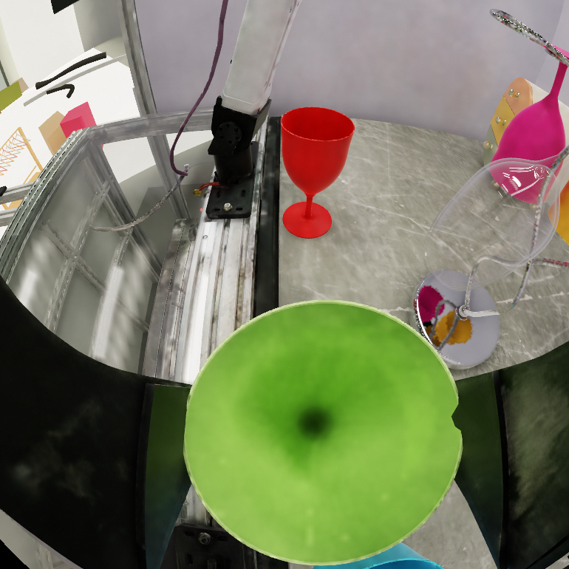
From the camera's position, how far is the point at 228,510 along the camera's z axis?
0.07 metres

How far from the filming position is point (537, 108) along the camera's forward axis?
0.15 metres

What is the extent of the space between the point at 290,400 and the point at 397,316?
9.24 inches

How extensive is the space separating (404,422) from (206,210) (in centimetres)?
38.8

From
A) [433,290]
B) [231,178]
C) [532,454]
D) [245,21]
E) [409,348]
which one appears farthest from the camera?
[231,178]

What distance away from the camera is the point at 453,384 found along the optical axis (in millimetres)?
71

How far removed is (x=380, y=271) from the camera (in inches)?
14.72

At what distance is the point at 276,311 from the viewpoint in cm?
8.6

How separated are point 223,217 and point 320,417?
0.33 metres

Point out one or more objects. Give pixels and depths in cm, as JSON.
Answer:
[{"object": "silver wine glass rack", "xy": [457, 340], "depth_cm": 30.1}, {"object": "red wine glass", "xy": [308, 151], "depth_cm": 26.8}, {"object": "clear wine glass", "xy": [519, 213], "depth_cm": 10.1}, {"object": "green wine glass", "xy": [329, 462], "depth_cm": 13.4}]

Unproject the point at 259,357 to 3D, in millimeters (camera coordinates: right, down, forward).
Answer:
(-10, 30, 112)

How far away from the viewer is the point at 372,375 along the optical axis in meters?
0.13

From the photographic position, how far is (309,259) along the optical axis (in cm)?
38.3

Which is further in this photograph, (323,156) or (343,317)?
(323,156)

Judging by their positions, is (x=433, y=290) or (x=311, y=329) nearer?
(x=311, y=329)

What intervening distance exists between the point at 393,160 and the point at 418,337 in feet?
1.75

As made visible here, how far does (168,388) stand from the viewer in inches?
2.54

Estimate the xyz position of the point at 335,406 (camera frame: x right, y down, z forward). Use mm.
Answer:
(30, 75, 159)
